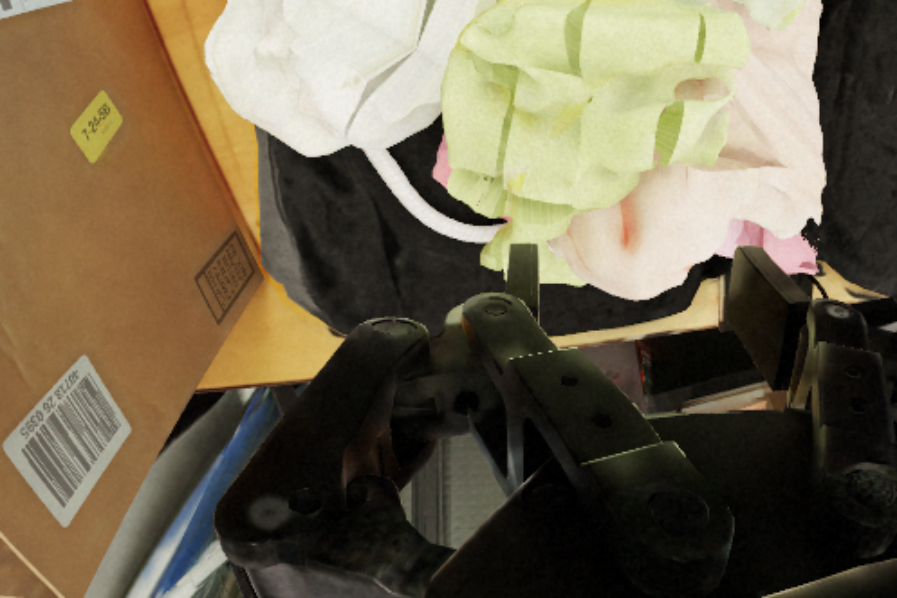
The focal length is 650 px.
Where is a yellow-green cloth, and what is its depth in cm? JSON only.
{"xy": [535, 71], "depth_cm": 22.7}
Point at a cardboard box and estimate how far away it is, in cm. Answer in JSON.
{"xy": [78, 208], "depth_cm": 29.9}
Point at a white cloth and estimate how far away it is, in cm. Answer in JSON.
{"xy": [352, 17], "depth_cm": 31.4}
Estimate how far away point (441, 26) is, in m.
0.314
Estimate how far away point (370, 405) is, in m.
0.098
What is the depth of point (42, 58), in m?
0.282
